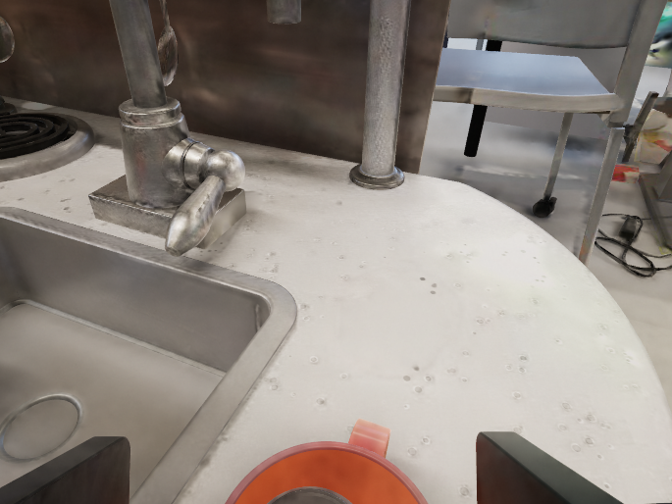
the chair near (x=544, y=79) distance from lens:
97 cm
measured depth of the tap lever near (x=203, y=164):
26 cm
camera-to-spot at (x=667, y=345) distance:
99 cm
the spot at (x=9, y=298) observed depth:
32 cm
